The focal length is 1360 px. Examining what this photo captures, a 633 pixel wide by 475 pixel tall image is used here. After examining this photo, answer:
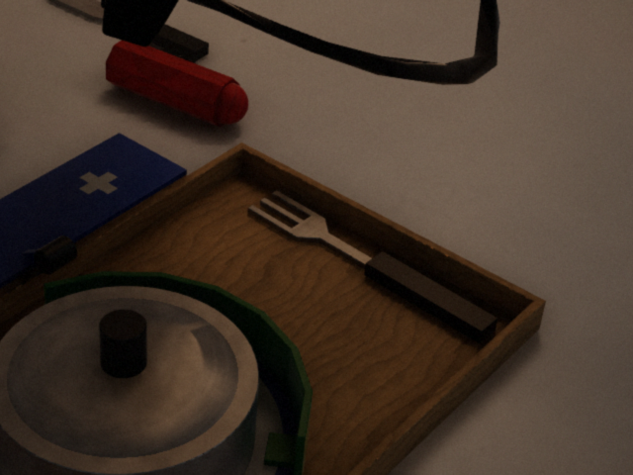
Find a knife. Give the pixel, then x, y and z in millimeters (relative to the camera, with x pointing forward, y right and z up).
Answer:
[177,44], at (728, -75, 104)

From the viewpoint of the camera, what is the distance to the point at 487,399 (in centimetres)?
54.0

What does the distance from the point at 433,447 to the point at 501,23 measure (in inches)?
13.59

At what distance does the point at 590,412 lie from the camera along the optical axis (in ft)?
1.768

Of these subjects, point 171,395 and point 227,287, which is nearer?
point 171,395

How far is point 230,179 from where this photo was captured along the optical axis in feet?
2.098

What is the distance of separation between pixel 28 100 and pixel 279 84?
0.130m

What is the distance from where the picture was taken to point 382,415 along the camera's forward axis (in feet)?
1.719

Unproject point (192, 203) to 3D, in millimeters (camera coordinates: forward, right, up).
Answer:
(623, -57, 16)

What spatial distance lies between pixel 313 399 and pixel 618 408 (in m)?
0.123

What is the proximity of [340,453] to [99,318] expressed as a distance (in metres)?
0.103

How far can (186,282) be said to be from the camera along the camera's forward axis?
20.70 inches

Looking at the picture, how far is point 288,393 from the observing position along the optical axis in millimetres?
511

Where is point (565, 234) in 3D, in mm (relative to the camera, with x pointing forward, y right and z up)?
(631, 116, 2)

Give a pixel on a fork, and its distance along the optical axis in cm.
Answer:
(411, 279), 58.0 cm

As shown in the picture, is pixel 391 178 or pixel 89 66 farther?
pixel 89 66

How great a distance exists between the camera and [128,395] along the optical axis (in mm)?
456

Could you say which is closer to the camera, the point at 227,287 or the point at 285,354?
the point at 285,354

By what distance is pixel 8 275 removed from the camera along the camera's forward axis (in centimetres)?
54.8
